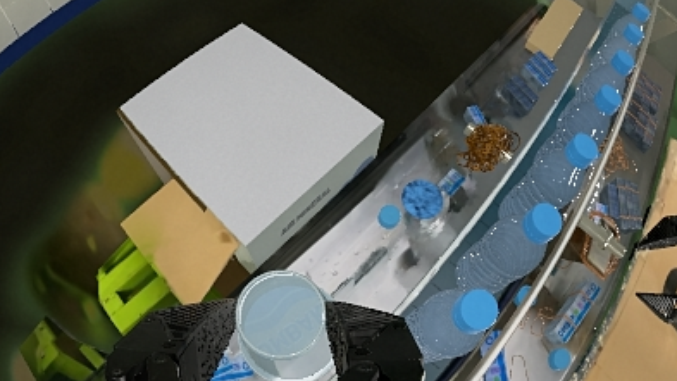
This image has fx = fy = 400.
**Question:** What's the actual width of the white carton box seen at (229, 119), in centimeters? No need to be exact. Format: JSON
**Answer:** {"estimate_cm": 37}

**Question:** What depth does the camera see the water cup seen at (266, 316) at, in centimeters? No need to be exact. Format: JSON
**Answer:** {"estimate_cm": 18}

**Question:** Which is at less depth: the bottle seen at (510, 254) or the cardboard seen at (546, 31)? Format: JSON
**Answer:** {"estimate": "bottle"}

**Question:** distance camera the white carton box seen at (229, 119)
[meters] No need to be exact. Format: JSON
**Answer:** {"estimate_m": 0.54}

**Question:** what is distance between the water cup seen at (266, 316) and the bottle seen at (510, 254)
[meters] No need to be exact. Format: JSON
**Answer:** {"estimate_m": 0.26}

